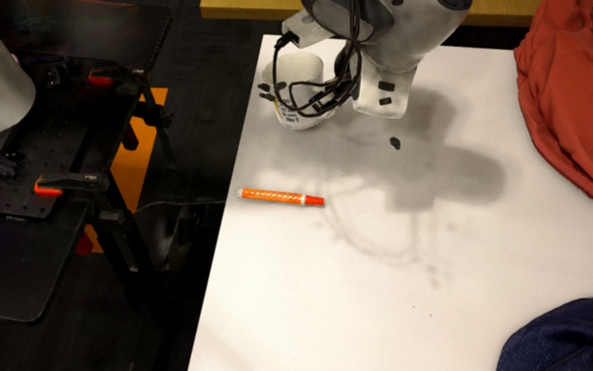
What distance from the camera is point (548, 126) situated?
1017 millimetres

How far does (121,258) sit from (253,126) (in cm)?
41.7

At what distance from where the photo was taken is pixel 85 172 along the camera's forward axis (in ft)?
3.11

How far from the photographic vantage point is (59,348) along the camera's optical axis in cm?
162.8

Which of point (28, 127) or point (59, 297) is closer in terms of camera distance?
point (28, 127)

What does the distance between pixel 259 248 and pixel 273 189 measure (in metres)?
0.10

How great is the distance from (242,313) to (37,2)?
0.70m

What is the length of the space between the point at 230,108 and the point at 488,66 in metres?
1.07

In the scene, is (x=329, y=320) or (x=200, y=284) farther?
(x=200, y=284)

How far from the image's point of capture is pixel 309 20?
0.80 m

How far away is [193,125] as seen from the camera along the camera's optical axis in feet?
6.63

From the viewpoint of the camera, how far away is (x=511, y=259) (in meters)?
0.92

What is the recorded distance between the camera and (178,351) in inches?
63.44

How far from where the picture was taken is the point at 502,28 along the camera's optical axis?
2206 mm

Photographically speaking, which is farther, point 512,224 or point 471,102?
point 471,102

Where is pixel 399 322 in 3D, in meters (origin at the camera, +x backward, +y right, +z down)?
(-0.874, 0.139, 0.184)

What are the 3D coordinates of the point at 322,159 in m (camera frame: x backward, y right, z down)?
(-1.033, 0.042, -0.042)
